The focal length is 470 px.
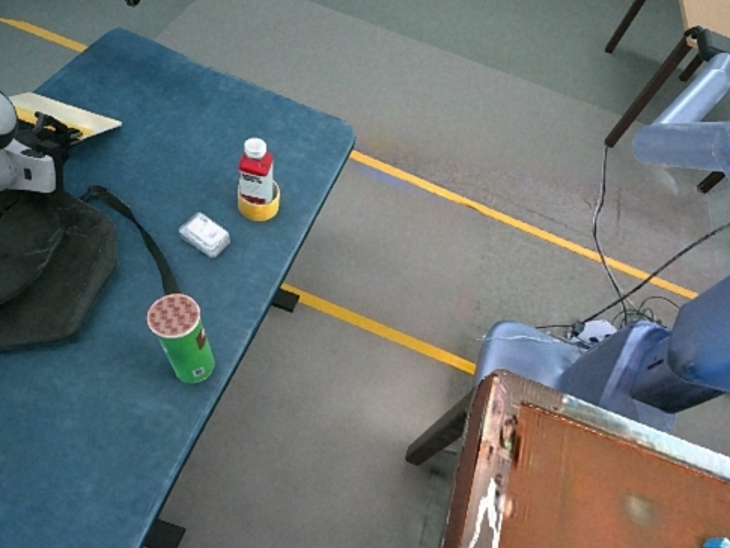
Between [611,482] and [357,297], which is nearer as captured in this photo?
[611,482]

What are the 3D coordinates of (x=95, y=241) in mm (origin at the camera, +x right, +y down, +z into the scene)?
(-509, -63, 943)

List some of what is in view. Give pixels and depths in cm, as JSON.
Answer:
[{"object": "yellow tape roll", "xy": [261, 213], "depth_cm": 105.2}, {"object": "green chip can", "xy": [196, 362], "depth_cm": 80.1}, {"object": "red bottle", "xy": [256, 172], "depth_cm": 96.3}]

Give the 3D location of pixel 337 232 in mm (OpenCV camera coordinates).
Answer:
(-109, -182, 2058)

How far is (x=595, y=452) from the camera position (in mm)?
908

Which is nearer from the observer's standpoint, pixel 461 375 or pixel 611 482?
pixel 611 482

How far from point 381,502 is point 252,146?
3.868ft

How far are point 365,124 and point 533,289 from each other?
1205 millimetres

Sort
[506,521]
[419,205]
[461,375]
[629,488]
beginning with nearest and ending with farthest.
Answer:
[506,521] < [629,488] < [461,375] < [419,205]

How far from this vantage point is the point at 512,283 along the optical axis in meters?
2.059

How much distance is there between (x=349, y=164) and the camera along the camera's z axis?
2281mm

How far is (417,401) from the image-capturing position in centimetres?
171.3

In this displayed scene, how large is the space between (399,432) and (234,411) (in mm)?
567

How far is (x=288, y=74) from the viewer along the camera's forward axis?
255.3 cm

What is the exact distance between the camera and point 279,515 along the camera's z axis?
1463mm

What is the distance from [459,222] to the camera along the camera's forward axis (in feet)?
7.223

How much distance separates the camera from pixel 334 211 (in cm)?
211.6

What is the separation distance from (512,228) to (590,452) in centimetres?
147.7
